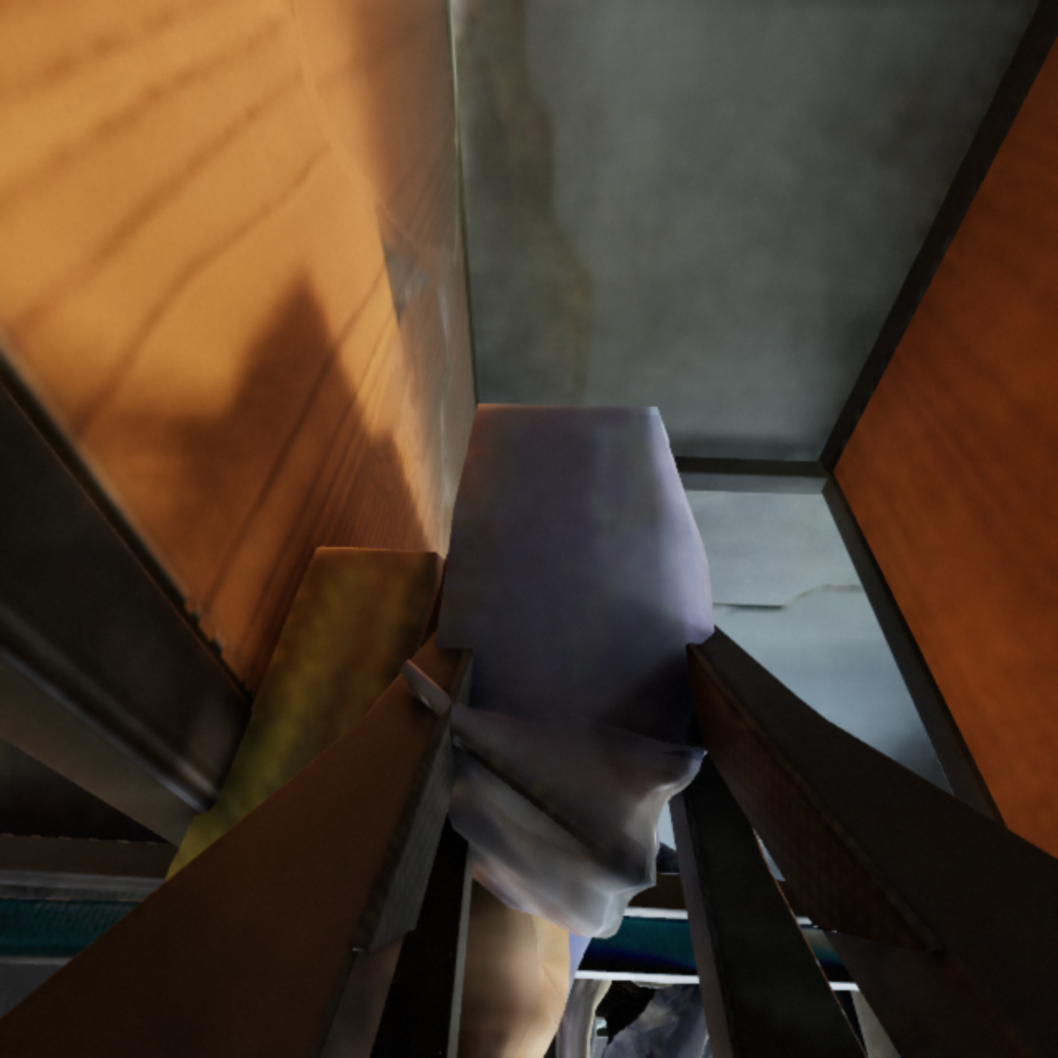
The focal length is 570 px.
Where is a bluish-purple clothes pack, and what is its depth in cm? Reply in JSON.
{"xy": [586, 693], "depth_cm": 7.2}
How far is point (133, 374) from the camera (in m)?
0.077
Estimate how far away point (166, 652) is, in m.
0.084
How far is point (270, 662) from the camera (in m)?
0.118
